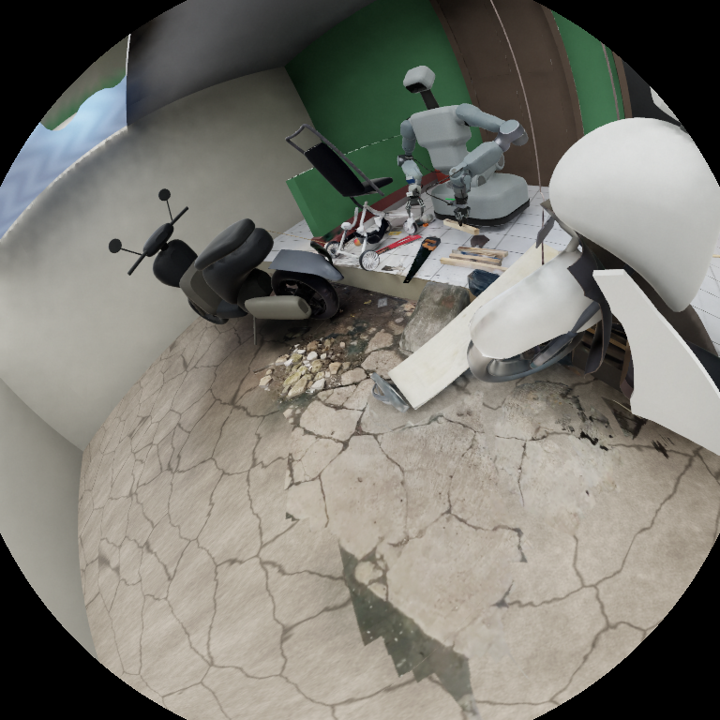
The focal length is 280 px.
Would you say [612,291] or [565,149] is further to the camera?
[565,149]

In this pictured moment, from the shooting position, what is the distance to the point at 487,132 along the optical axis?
5.593 ft

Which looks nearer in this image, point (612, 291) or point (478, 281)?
point (612, 291)

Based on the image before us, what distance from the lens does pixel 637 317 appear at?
1.095 ft

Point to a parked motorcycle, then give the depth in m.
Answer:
(219, 265), 1.277 m

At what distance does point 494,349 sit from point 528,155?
229.9 cm

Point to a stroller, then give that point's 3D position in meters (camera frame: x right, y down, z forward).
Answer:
[315,155], at (-0.262, -1.206, 1.294)

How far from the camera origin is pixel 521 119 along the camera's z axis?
1.39m

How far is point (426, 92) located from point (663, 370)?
5.282 feet

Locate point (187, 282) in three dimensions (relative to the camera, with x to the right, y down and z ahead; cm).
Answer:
(-122.4, -54.7, 162.9)

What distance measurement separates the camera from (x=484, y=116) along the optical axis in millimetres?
834

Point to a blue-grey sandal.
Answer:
[391, 397]

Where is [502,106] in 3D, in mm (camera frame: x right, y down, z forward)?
(1208, -2158, 1398)

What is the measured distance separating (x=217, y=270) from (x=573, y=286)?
155.1 centimetres

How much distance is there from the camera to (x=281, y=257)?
132.0 cm

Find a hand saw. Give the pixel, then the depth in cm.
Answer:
(415, 265), 142.3 cm

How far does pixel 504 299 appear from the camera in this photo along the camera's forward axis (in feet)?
2.00

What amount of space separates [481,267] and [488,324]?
0.70 meters

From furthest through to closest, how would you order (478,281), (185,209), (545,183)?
1. (545,183)
2. (185,209)
3. (478,281)

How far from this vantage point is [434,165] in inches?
51.61

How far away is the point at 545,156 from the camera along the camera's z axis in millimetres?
1513
